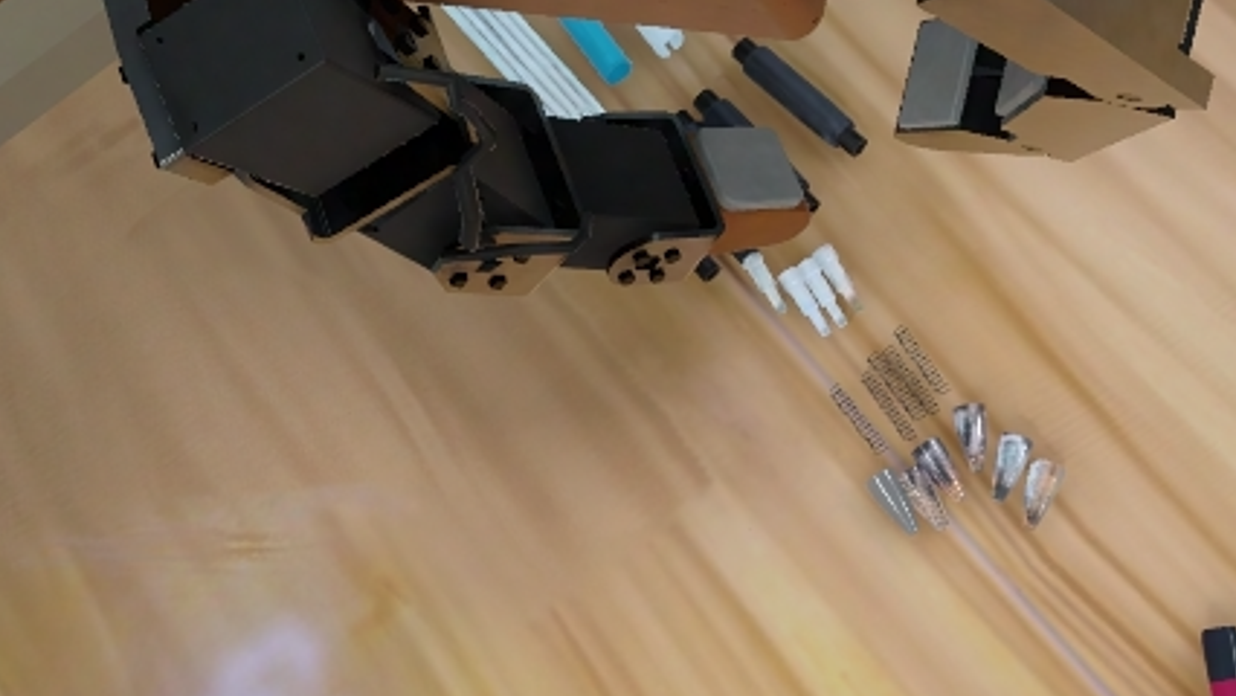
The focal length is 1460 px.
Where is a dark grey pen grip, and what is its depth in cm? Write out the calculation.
Location: (755, 62)
Edges: (737, 45), (863, 150)
Size in the image = sqrt((863 - 737)**2 + (150 - 45)**2) = 164 px
Actual size ~ 5.0 cm
Depth = focal length * actual size / size in the image = 1460 * 5.0 / 164 = 44.5 cm
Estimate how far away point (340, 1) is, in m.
0.254
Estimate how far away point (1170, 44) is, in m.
0.256
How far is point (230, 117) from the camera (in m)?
0.244
